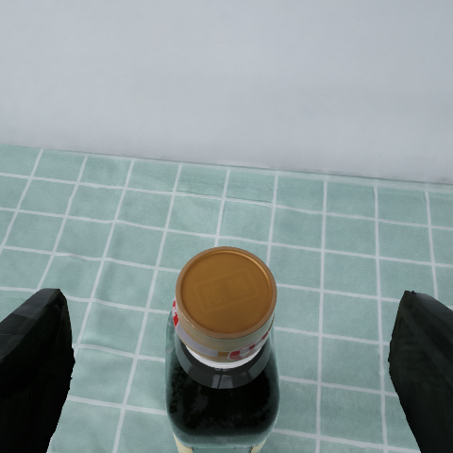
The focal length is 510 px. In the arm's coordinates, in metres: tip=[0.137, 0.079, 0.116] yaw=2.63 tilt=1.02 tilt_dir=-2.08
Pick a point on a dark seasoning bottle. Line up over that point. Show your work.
Dark seasoning bottle: pixel (231, 334)
Going straight down, the gripper lands at: (223, 409)
Error right in the image ≈ 0.001 m
Error up in the image ≈ 0.010 m
Image right, in the arm's axes = (cos(yaw), sin(yaw)) = (cos(2.63), sin(2.63)) = (-0.872, 0.490)
Image up, in the arm's axes = (-sin(yaw), cos(yaw)) = (-0.490, -0.872)
Move = error right × image right + error up × image up = 0.001 × (-0.872, 0.490) + 0.010 × (-0.490, -0.872) = (-0.006, -0.008) m
Goal = tip + move = (0.137, 0.079) + (-0.006, -0.008) = (0.131, 0.071) m
Length of the move = √((-0.006)² + (-0.008)²) = 0.010 m
Already lined up (within 0.02 m)? 0.010 < 0.02, so yes
